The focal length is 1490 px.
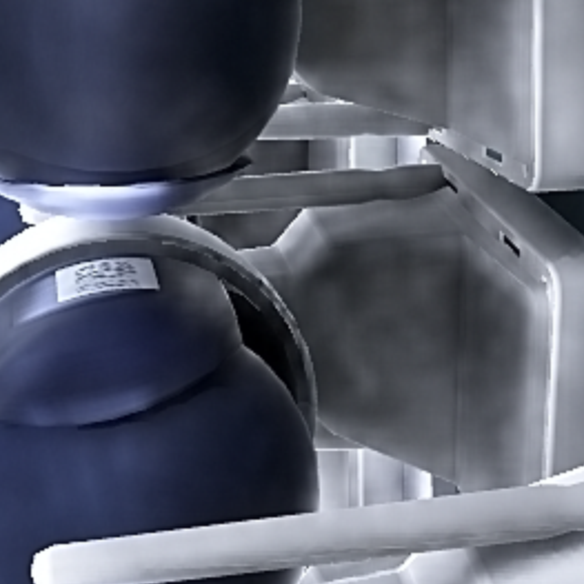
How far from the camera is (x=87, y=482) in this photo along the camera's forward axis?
0.346 m

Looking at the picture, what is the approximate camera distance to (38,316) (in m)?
0.383

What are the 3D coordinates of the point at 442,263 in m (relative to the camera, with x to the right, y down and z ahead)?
(0.047, -0.009, 0.462)

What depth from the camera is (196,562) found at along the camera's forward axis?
1.041 feet

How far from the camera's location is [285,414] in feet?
1.234

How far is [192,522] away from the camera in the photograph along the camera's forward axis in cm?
34.8

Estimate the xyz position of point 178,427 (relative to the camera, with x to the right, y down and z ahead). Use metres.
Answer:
(-0.026, 0.031, 0.352)

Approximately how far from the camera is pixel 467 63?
443 mm

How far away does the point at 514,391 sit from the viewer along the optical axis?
0.428 meters

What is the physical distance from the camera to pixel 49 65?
0.328m

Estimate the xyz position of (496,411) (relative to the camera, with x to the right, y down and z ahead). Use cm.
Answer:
(6.1, 3.6, 44.4)

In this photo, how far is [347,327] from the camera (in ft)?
1.589
